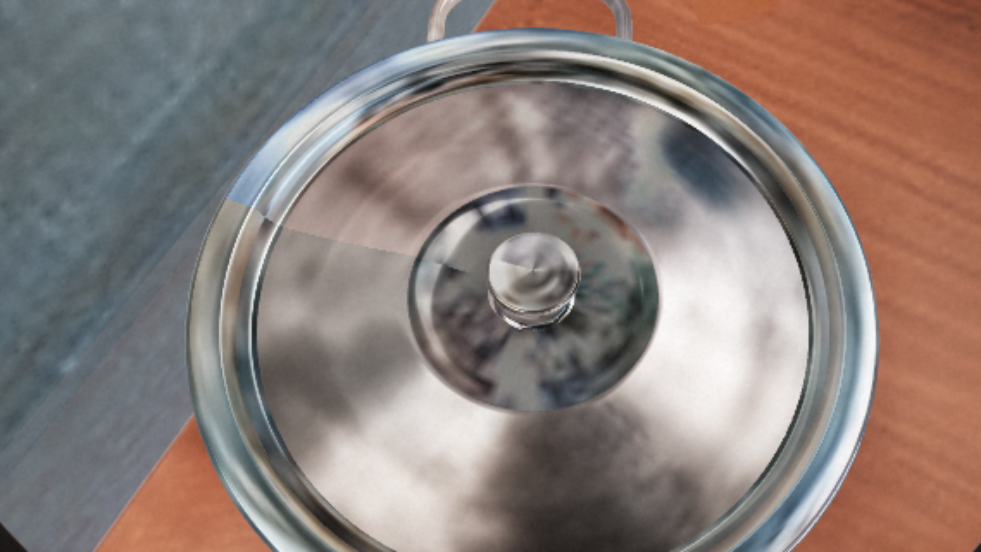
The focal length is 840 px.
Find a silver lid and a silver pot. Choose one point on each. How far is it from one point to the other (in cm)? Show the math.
Silver lid: pixel (662, 418), depth ≈ 11.5 cm
Silver pot: pixel (435, 33), depth ≈ 14.5 cm
Difference across the image ≈ 7.4 cm
Depth difference = 14.5 − 11.5 = 3.0 cm
Straight-line distance = √(difference across the image² + depth difference²) = √(7.4² + 3.0²) = 8.0 cm
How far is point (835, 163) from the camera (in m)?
0.170
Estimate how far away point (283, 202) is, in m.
0.129
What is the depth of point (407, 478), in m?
0.113
